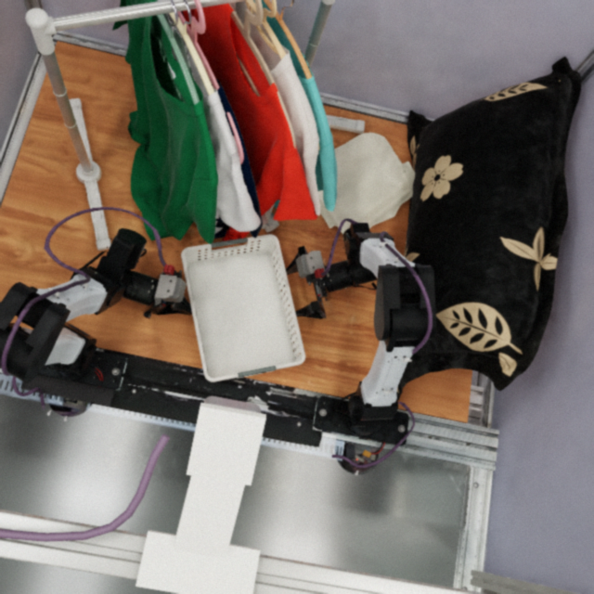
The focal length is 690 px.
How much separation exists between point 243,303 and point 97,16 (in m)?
0.670

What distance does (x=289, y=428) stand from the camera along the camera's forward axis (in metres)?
1.457

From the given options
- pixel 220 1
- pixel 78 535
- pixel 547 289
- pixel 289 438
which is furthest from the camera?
pixel 289 438

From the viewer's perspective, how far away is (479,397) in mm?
1560

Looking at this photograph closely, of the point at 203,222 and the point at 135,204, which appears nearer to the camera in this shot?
the point at 203,222

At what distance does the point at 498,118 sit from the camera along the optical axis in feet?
4.680

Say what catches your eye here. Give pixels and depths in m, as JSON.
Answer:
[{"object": "metal clothes rail", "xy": [85, 168], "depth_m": 1.502}, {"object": "black floral furnishing", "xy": [485, 222], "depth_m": 1.341}, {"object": "purple cable", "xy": [109, 526], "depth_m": 0.484}, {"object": "white plastic basket", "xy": [251, 339], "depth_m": 1.502}, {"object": "beige hanger", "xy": [246, 33], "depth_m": 1.202}]

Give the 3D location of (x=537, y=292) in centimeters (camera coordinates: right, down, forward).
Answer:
(45.4, -0.8, 130.1)

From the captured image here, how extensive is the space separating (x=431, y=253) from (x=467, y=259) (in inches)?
3.42

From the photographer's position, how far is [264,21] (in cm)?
118.7

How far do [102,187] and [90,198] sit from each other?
4.4 centimetres

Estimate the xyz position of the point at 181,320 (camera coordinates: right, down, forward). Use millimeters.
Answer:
(-250, 51, 1494)

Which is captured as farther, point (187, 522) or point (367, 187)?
point (367, 187)

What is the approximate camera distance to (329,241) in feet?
5.245

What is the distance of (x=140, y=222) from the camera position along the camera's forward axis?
1545 millimetres

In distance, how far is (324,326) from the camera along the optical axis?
1.538m

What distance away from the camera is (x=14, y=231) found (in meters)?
1.497

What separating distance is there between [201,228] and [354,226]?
32.1cm
